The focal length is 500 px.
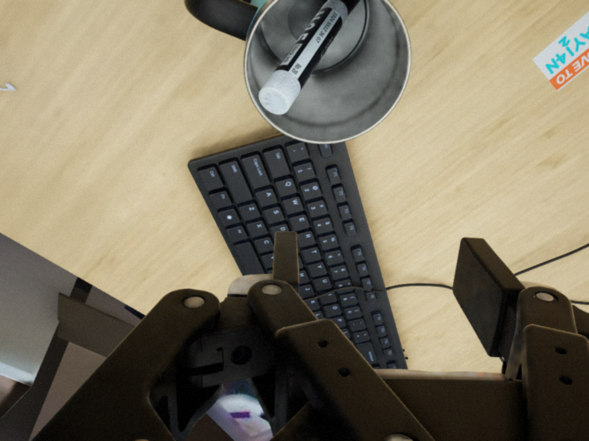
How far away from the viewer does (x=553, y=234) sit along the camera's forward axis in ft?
1.594

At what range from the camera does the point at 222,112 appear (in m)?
0.397

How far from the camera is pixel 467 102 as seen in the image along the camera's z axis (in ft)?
1.316

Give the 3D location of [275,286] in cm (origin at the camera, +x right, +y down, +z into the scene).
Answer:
(-0.5, 1.6, 12.4)

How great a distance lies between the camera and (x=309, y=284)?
0.478 m

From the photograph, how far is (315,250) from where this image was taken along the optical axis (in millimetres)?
452

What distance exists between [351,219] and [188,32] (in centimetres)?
19.9

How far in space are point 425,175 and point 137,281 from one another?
29.5 cm

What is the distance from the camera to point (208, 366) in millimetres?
121

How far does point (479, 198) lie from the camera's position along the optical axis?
457mm

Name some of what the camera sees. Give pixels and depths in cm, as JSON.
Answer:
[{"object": "marker", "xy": [324, 34], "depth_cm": 29.5}]

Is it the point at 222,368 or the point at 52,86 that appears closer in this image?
the point at 222,368

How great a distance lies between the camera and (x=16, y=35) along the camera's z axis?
0.356 meters

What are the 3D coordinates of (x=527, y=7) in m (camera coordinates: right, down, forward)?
(0.168, -0.154, 0.360)

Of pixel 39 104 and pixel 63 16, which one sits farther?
pixel 39 104

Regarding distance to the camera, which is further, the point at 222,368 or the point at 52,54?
the point at 52,54

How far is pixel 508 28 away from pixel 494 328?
30.6cm

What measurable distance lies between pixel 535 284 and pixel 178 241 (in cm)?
37.4
